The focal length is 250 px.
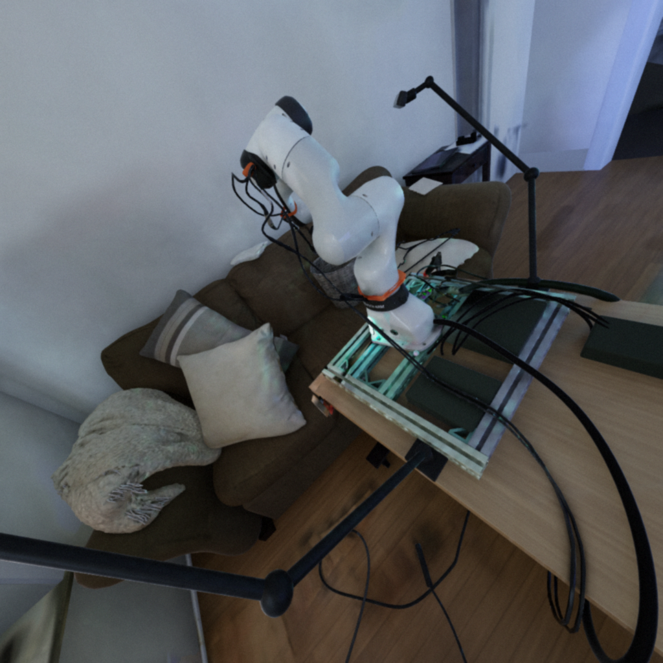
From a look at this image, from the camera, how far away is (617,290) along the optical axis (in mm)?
1365

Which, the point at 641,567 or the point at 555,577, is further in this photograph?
the point at 555,577

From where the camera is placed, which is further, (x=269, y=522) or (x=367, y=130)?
(x=367, y=130)

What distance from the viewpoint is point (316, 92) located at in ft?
4.71

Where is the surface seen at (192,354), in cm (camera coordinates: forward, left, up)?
(107.1, 60.5, -10.0)

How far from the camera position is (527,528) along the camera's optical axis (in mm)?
400

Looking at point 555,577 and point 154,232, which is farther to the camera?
point 154,232

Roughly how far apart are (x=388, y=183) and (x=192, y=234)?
3.884ft

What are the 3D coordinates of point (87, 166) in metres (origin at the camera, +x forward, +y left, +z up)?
(1.016, 1.007, 0.681)

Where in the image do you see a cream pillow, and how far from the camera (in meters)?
[249,388], 0.937 meters

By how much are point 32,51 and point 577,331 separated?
1899 millimetres

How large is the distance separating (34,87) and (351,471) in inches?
78.70

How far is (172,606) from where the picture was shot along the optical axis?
1.03m

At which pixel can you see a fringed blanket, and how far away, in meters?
[150, 424], 0.954 meters

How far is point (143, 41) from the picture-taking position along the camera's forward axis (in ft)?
3.23

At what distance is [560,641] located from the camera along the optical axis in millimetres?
722

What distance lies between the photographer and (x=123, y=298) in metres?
1.24

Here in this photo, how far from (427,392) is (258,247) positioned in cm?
119.2

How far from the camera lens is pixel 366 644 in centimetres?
85.5
